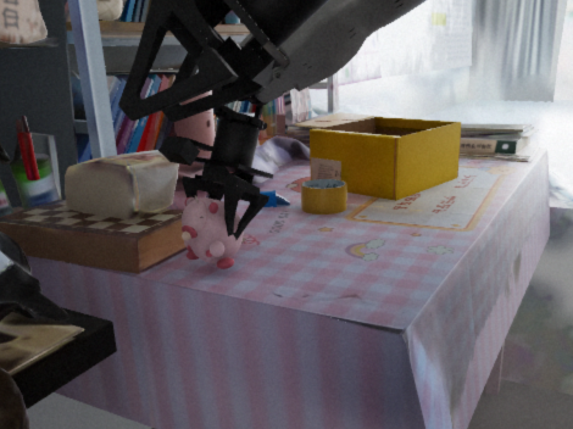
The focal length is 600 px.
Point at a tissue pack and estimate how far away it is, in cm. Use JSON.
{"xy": [139, 174], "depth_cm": 86.6}
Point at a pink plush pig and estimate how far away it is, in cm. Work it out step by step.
Pixel: (205, 219)
Opposite edges: (205, 261), (220, 201)
Apparent span = √((220 − 205)² + (261 − 201)²) = 62 px
Physical span ≈ 8.3 cm
Depth = focal length × physical span ÷ apparent span = 600 × 8.3 ÷ 62 = 80.3 cm
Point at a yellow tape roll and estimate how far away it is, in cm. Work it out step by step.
Pixel: (316, 191)
Opposite edges: (301, 196), (347, 196)
Apparent span = 347 − 301 = 46 px
Physical span ≈ 8.1 cm
Depth = focal length × physical span ÷ apparent span = 600 × 8.1 ÷ 46 = 105.7 cm
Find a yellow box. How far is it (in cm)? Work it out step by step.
Pixel: (434, 148)
Opposite edges: (309, 153), (458, 163)
Apparent span = √((458 − 309)² + (163 − 153)²) = 149 px
Physical span ≈ 31.6 cm
Depth = focal length × physical span ÷ apparent span = 600 × 31.6 ÷ 149 = 127.2 cm
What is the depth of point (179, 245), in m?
0.89
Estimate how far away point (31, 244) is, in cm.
89.3
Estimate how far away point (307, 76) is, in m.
0.80
